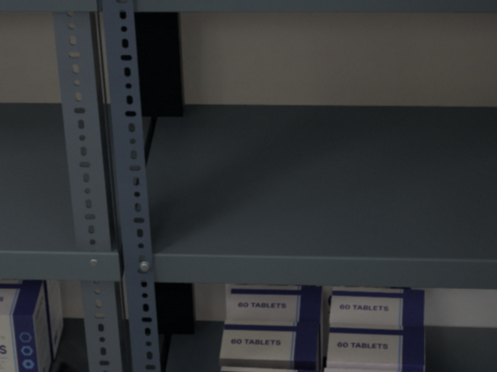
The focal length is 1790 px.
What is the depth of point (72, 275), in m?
2.318
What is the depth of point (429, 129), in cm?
252.9
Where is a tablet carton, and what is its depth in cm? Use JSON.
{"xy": [363, 310], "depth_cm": 259.7}
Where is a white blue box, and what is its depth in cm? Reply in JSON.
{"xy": [3, 332], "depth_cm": 261.7}
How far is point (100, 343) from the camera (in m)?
2.371
